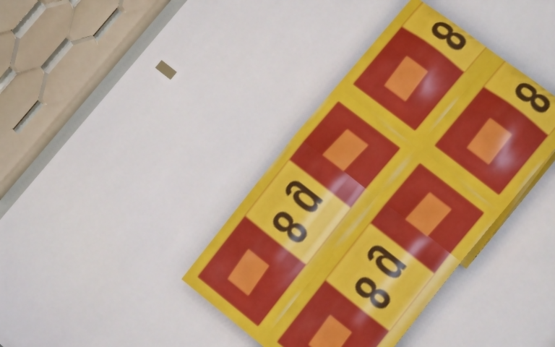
Distance of the spot at (x=256, y=225) from the lens, in metres? Roughly is fine. About 0.76 m
So which is further, the spot at (x=58, y=121) or the spot at (x=1, y=27)? The spot at (x=58, y=121)
Could you estimate how far the spot at (x=110, y=121) is from the camera, in metres? Roughly is fine. About 0.79 m
How distant is the spot at (x=433, y=332) from the spot at (x=337, y=311), in metres? Roughly is fine. About 0.04 m
How far from the camera would you say the spot at (x=433, y=332) is, in metres? Roughly is fine. About 0.75 m
distance from camera to the spot at (x=337, y=311), in metres? Roughly is fine. About 0.74 m
